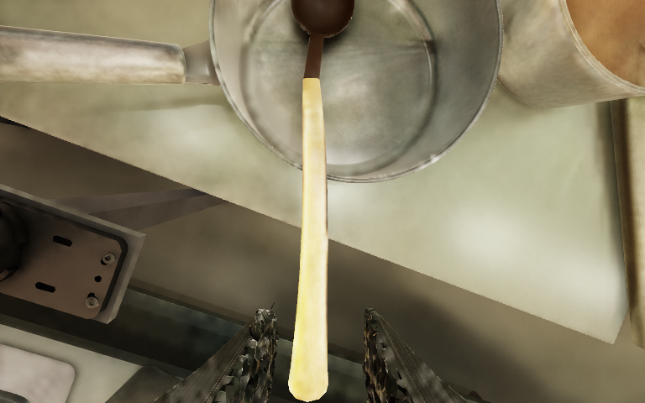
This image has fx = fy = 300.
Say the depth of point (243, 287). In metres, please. 1.078 metres
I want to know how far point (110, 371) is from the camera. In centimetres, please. 61.5 centimetres
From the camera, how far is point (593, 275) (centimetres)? 31.0 centimetres
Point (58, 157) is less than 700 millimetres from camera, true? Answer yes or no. no
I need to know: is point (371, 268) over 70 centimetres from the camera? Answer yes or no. yes
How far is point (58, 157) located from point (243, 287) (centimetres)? 74.4 centimetres
